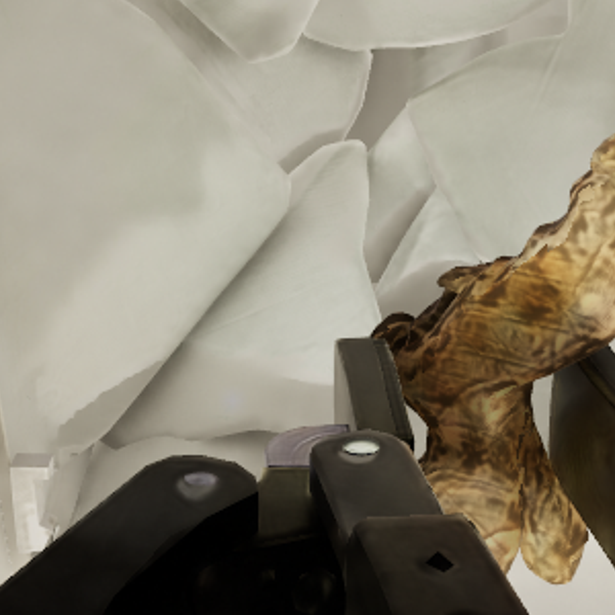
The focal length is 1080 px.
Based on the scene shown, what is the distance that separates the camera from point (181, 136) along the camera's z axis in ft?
1.604

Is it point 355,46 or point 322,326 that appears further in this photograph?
point 355,46

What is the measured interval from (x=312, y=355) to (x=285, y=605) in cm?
37.3

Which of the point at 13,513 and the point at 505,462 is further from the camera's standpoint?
the point at 13,513

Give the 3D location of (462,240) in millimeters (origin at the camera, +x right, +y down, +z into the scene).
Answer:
(87, -37, 605)

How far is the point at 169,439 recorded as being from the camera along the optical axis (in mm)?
507

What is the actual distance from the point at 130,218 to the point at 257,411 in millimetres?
107

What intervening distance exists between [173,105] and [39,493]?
0.676 feet

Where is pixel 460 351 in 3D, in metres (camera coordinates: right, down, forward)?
(0.022, 0.006, 0.157)

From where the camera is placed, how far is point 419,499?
114mm

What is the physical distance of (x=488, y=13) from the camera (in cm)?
62.3

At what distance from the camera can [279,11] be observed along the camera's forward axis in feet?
1.868

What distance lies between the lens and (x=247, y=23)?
561 millimetres

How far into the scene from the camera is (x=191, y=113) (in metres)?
0.498

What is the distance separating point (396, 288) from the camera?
61.3 cm

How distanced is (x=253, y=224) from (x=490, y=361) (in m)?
0.403
